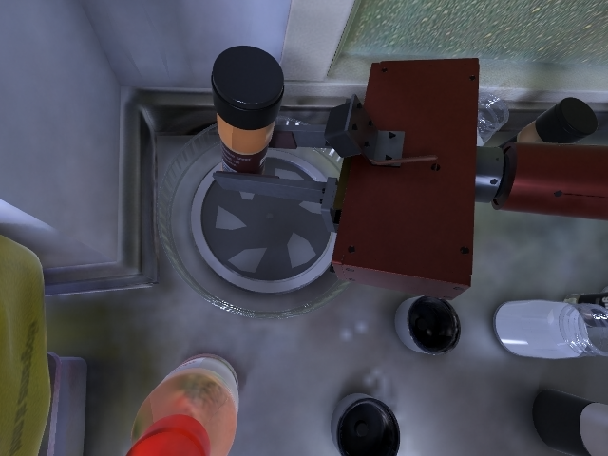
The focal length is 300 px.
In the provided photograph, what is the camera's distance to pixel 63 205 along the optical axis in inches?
6.17

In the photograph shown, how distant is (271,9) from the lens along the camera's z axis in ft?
0.741

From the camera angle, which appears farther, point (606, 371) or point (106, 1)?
point (606, 371)

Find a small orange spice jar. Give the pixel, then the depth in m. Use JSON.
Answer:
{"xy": [257, 83], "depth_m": 0.161}

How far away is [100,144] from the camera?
21.3 cm

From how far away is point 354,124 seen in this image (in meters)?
0.172

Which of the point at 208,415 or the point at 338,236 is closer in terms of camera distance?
the point at 208,415

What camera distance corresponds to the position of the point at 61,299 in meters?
0.245

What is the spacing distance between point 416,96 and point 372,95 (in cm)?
3.0

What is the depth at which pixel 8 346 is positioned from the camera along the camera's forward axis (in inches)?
4.97

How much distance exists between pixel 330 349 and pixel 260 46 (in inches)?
10.95

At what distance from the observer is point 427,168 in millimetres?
185

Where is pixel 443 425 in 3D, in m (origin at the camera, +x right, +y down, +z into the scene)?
(0.130, 0.185, 0.283)

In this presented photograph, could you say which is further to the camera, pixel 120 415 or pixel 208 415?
pixel 120 415

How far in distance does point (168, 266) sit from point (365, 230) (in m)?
0.189

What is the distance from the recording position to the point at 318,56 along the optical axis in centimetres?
27.2

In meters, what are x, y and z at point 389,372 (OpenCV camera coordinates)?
(0.081, 0.138, 0.286)

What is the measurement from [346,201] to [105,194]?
0.574ft

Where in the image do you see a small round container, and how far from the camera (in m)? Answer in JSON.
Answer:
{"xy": [420, 333], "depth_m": 0.299}
